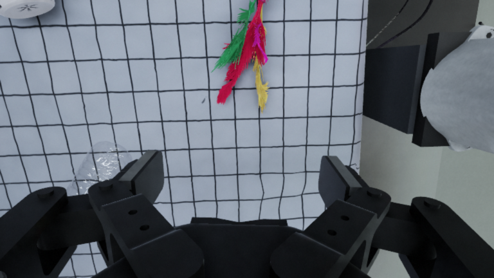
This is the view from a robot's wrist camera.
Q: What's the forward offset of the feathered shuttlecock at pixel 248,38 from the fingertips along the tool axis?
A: 0.256 m
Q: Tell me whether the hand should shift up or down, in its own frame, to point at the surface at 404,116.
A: down
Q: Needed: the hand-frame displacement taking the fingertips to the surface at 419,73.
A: 0.272 m to the right, 0.024 m up and 0.293 m forward
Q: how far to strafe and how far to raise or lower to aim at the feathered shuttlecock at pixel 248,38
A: 0.005 m to the right and 0.075 m up
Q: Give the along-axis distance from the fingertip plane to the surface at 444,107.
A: 0.235 m
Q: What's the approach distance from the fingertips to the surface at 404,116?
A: 0.302 m
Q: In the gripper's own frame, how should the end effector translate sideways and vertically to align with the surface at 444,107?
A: 0.280 m to the right and 0.018 m down
